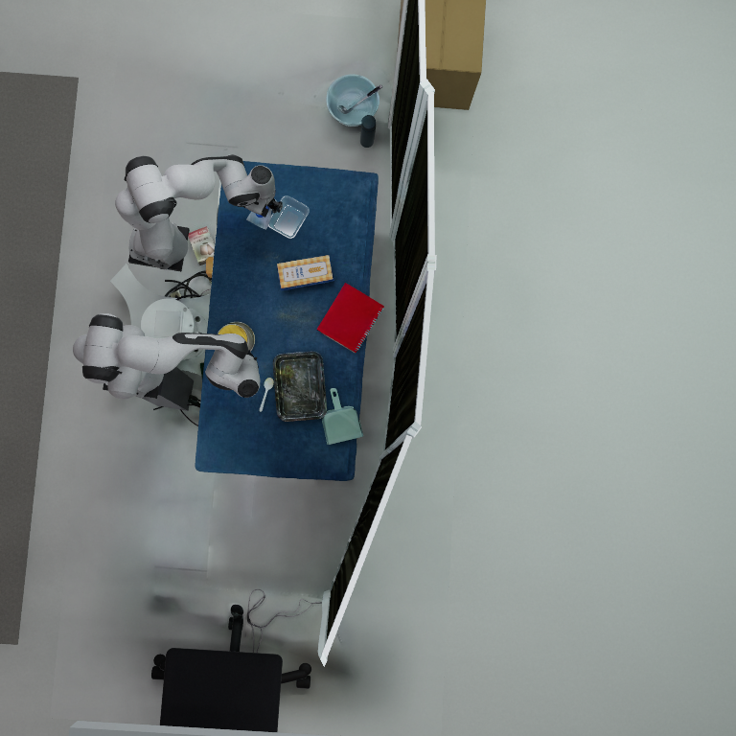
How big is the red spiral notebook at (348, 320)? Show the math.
Actual size ≈ 21.7 cm
Opposite edges: (336, 341), (365, 294)
Size in the image = √((365 − 336)² + (341 − 294)²) = 55 px
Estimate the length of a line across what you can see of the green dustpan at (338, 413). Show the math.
Actual size ≈ 20.5 cm
Opposite edges: (333, 388), (345, 440)
Size in the image = √((345 − 333)² + (440 − 388)²) = 53 px
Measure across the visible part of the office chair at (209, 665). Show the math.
Actual size ≈ 67.2 cm
Opposite edges: (154, 662), (310, 671)
Size in the image = √((310 − 154)² + (671 − 662)²) = 156 px
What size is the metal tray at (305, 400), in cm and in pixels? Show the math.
Actual size ≈ 26.0 cm
Opposite edges: (297, 352), (302, 420)
Size in the image = √((302 − 297)² + (420 − 352)²) = 68 px
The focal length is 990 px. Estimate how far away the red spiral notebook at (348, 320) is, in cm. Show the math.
Depth = focal length × actual size ÷ size in the image = 990 × 21.7 ÷ 55 = 390.6 cm
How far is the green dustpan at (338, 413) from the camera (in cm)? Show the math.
Depth = focal length × actual size ÷ size in the image = 990 × 20.5 ÷ 53 = 382.9 cm
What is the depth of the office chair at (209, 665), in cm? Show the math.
Depth = focal length × actual size ÷ size in the image = 990 × 67.2 ÷ 156 = 426.5 cm
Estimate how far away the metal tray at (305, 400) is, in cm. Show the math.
Depth = focal length × actual size ÷ size in the image = 990 × 26.0 ÷ 68 = 378.5 cm
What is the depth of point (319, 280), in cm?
380.6
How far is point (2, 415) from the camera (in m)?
4.461
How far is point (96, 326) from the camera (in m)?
3.079
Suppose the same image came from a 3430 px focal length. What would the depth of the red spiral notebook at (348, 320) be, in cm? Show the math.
Depth = focal length × actual size ÷ size in the image = 3430 × 21.7 ÷ 55 = 1353.3 cm
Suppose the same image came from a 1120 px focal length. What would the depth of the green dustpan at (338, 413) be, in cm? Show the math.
Depth = focal length × actual size ÷ size in the image = 1120 × 20.5 ÷ 53 = 433.2 cm
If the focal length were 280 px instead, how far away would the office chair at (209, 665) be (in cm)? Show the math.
Depth = focal length × actual size ÷ size in the image = 280 × 67.2 ÷ 156 = 120.6 cm
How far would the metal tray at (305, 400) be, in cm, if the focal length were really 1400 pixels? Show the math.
Depth = focal length × actual size ÷ size in the image = 1400 × 26.0 ÷ 68 = 535.3 cm
